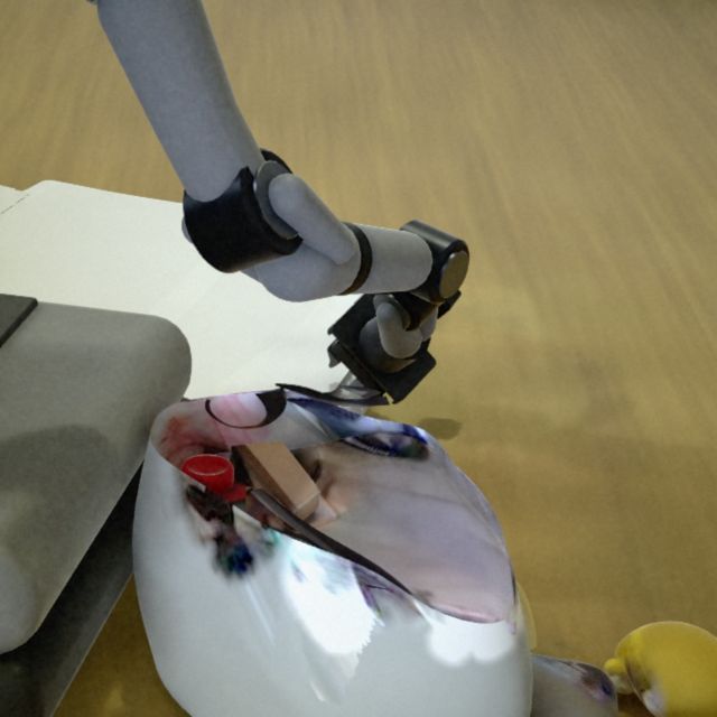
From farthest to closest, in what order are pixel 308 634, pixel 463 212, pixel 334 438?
pixel 463 212 > pixel 334 438 > pixel 308 634

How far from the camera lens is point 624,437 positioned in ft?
6.41

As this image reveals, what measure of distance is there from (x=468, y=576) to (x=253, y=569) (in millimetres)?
157

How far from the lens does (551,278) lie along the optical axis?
2.35m

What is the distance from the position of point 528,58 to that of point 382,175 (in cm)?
71.0

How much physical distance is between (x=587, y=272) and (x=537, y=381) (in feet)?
1.13

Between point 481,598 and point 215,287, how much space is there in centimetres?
92.2

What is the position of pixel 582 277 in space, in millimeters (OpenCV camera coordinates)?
(275, -100, 2357)

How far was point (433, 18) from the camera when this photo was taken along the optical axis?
350.0 cm

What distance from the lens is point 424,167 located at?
2712 mm

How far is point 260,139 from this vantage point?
278.8cm

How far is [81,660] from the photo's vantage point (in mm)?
1413

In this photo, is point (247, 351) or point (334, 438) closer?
point (334, 438)

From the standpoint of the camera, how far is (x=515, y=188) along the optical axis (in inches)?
104.31

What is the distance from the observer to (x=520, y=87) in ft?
10.21

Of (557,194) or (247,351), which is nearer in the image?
(247,351)

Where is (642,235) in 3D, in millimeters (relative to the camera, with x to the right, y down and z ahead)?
(372, -161, 2505)

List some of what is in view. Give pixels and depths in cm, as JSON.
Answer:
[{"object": "printed bag", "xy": [343, 622], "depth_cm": 137.3}]
